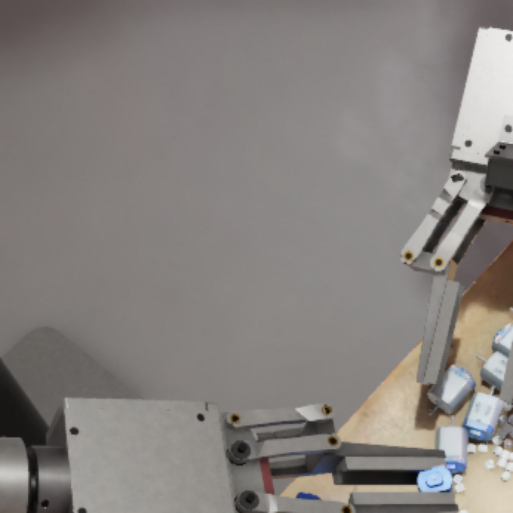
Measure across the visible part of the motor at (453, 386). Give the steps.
Actual span ≈ 3.5 cm
Opposite edges: (428, 414), (467, 372)
Span in the image = sqrt((467 - 428)^2 + (414 - 372)^2) = 57 px
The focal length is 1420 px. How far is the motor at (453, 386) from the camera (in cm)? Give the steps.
Distance = focal length * actual span / span in the image = 1420 * 3.5 / 57 = 87.2 cm
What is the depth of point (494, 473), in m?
0.847
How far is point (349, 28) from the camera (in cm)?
201.3
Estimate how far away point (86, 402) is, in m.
0.705
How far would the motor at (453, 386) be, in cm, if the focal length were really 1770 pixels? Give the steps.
Distance = focal length * actual span / span in the image = 1770 * 3.5 / 57 = 108.7 cm
